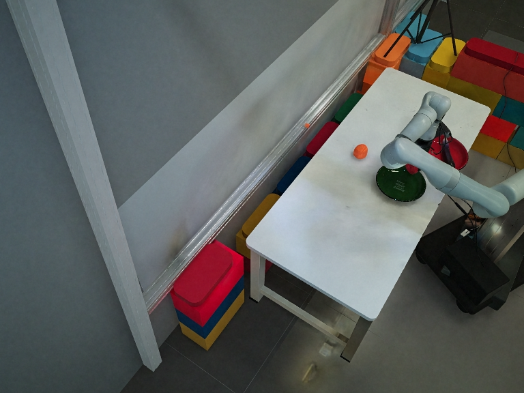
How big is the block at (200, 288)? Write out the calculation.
True span: about 33.5 cm
Endpoints: (182, 313), (231, 249)
Apparent span = sqrt((231 - 182)^2 + (313 - 249)^2) = 81 px
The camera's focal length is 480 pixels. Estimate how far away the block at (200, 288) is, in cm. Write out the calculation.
Depth = focal length * true span / apparent span = 480 * 33.5 / 81 = 198.5 cm
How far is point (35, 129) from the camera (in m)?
1.033
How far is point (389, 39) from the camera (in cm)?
290.6
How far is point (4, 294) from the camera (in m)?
1.193
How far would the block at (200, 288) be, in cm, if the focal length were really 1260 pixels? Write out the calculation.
Depth = focal length * true span / apparent span = 1260 * 33.5 / 81 = 521.1 cm
